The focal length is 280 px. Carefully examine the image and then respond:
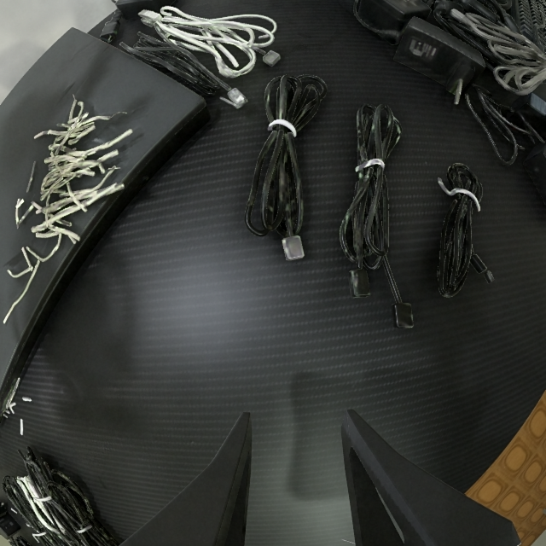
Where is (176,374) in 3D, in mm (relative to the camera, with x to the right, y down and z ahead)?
(-60, 63, 159)

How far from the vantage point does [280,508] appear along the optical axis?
0.149 m

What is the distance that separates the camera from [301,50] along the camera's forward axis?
173mm

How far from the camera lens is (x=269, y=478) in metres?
0.152

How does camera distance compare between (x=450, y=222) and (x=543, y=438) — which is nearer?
(x=450, y=222)

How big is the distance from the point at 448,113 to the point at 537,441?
167.3 cm

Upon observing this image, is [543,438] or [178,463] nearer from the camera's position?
[178,463]

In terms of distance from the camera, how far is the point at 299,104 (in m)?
0.150

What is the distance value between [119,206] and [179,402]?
0.131m

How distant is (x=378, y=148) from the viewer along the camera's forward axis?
13.8cm

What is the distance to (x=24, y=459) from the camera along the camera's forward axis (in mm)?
135

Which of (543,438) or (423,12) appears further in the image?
(543,438)

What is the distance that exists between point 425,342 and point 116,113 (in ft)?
0.811

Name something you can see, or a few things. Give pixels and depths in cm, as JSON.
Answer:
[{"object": "long black adapter", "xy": [420, 45], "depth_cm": 14.2}, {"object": "untied black cable", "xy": [198, 78], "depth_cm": 15.7}, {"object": "black tied cable", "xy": [59, 495], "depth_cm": 14.0}]

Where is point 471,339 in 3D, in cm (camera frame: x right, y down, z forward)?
(13.5, 4.5, 15.4)

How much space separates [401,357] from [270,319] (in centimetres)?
8.4

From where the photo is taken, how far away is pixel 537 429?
2.572 ft

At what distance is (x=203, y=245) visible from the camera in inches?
6.44
